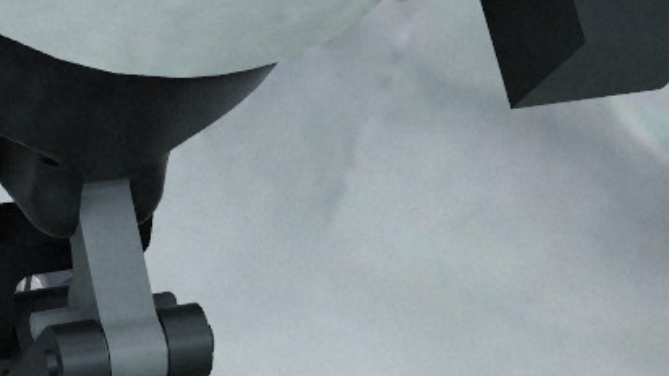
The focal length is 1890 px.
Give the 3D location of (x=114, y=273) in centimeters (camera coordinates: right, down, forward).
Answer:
(-3.4, 1.3, 29.2)

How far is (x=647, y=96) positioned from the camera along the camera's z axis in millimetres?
501

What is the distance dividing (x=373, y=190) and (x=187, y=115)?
0.210m

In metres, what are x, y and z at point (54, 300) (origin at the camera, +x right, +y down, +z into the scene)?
(-0.051, 0.021, 0.343)

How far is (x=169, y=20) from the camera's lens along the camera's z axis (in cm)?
21.7

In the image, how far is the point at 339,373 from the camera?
0.461 meters

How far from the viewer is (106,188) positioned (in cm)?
29.5

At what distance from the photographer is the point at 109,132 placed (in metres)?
0.269

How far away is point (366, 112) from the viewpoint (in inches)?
19.09

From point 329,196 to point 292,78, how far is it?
33 millimetres

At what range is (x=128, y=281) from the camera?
0.959 feet

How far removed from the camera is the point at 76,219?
0.959ft

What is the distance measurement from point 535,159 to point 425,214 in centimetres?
3.3

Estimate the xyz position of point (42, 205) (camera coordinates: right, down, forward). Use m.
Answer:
(-0.045, 0.003, 0.291)

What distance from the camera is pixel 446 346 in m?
0.469
